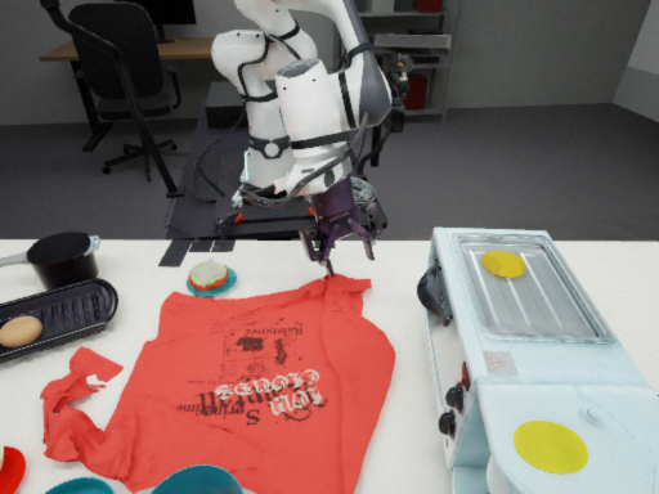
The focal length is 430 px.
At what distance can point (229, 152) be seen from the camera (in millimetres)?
1533

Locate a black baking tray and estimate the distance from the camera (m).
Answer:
[54,306], 0.830 m

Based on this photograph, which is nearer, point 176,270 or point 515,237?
point 515,237

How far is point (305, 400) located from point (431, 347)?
0.214 metres

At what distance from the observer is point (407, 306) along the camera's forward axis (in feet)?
2.775

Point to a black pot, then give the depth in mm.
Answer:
[50,252], 902 mm

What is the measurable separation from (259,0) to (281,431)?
2.778ft

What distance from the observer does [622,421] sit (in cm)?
40.7

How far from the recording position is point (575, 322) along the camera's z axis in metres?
0.533

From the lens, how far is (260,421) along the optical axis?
0.631 meters

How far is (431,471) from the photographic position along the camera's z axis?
22.74 inches

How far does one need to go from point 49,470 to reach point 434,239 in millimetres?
638

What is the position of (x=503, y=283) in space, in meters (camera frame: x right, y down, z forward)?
(0.243, 0.051, 0.598)

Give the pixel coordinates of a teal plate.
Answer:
(223, 286)

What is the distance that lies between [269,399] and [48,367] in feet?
1.251

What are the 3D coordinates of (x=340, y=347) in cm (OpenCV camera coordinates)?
(1.9, 17.5, 74.2)

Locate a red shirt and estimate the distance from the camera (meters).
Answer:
[213, 387], 0.678 meters

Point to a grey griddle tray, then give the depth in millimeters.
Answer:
[547, 304], 562 millimeters

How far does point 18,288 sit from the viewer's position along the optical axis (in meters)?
0.879

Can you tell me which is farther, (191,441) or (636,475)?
(191,441)

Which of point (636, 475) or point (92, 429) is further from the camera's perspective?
point (92, 429)

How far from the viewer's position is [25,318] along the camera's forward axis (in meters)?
0.773
